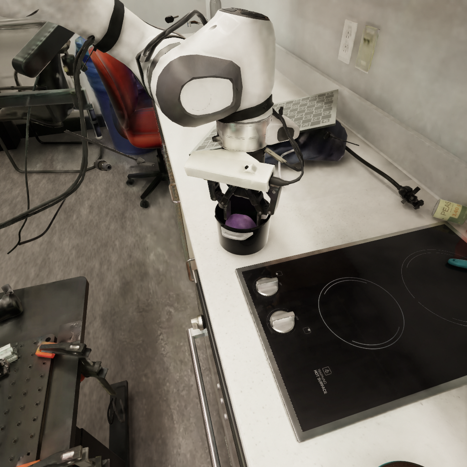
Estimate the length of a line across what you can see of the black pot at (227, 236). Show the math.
Actual size ≈ 10.7 cm
Edge pixels: (216, 226), (267, 238)
Apparent size = √((267 - 216)² + (238 - 226)²) = 52 px
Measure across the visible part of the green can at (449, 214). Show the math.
Actual size ≈ 4.2 cm
Edge pixels: (447, 221), (453, 202)
Apparent size = √((453 - 447)² + (221 - 202)²) = 20 px
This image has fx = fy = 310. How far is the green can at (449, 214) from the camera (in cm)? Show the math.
Depth = focal length × actual size / apparent size = 310 × 4.2 / 20 = 65.1 cm
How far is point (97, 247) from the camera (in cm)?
189.2
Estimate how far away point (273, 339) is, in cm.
49.8
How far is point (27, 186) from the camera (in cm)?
76.8
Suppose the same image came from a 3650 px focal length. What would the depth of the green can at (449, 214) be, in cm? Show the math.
Depth = focal length × actual size / apparent size = 3650 × 4.2 / 20 = 766.5 cm
